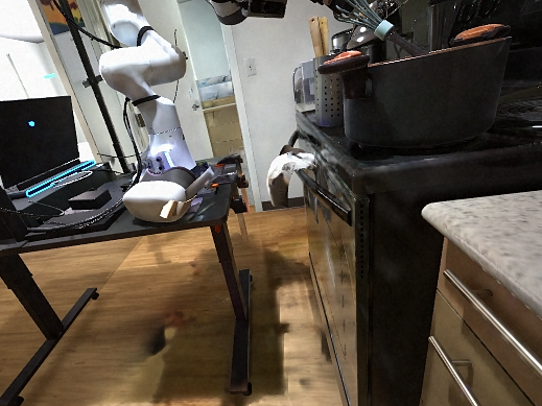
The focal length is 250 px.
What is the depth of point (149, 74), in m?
0.723
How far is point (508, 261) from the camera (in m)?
0.229
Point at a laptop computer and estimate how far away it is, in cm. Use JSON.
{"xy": [33, 134], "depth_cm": 85.3}
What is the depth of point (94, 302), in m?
1.568
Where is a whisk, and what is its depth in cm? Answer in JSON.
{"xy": [390, 31], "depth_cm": 42.7}
